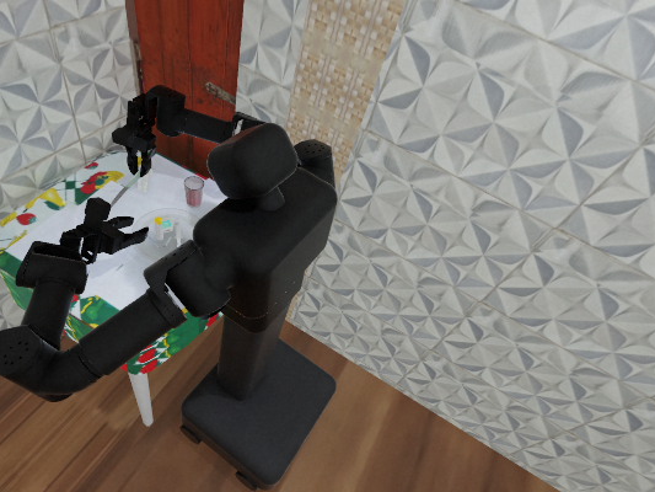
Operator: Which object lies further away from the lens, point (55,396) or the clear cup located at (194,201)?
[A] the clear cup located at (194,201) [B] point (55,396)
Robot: A
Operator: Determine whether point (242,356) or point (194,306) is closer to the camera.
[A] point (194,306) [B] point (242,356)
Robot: A
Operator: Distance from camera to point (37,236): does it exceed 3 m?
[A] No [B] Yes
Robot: A
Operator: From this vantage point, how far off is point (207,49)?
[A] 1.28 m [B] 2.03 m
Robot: A
